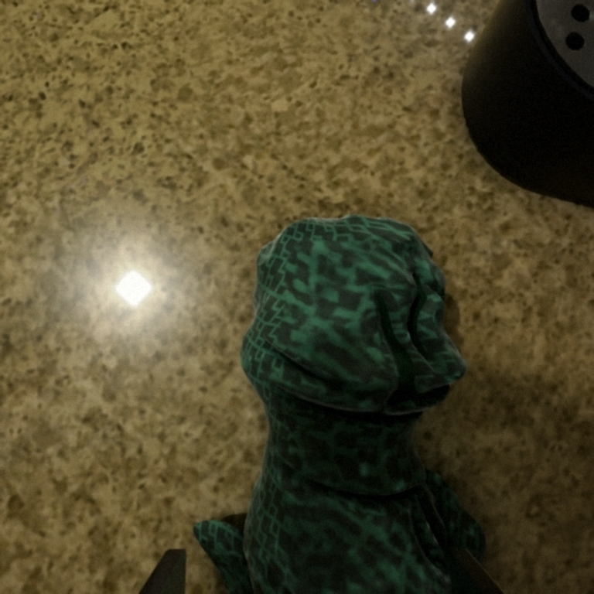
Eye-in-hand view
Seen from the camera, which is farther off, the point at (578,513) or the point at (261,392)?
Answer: The point at (578,513).
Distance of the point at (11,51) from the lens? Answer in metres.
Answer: 0.194 m.
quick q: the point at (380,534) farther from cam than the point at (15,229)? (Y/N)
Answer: N.
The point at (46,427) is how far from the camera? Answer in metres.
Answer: 0.169 m.
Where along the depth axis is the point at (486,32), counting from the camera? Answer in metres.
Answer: 0.163 m.
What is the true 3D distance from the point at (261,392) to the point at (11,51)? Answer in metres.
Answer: 0.199 m.
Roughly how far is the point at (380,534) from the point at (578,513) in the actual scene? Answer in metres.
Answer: 0.101 m.
